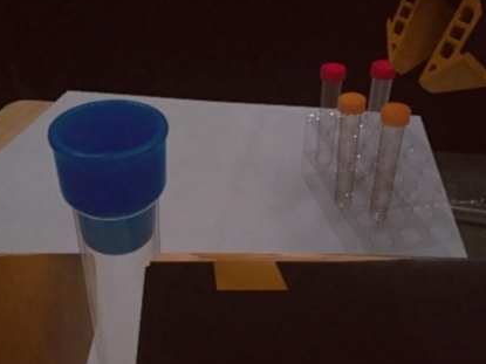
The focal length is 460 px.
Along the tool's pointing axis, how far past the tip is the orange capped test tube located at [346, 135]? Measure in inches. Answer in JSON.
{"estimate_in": 11.7}
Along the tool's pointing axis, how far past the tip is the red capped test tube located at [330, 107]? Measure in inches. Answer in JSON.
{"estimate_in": 13.3}
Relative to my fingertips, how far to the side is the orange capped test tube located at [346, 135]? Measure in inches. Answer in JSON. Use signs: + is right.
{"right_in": 5.6}
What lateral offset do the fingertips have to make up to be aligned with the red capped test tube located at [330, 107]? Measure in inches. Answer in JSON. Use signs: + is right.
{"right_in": 5.6}
